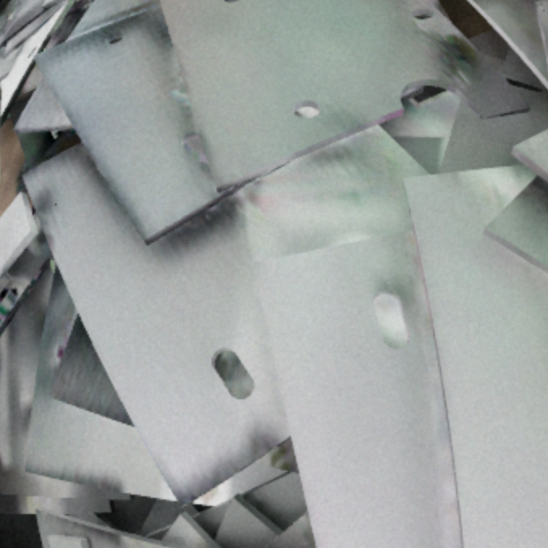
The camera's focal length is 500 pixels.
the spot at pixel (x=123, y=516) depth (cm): 11.0
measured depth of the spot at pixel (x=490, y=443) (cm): 5.1
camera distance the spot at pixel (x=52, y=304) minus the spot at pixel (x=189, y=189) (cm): 2.3
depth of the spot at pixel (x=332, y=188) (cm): 7.6
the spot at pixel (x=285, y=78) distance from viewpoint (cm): 8.5
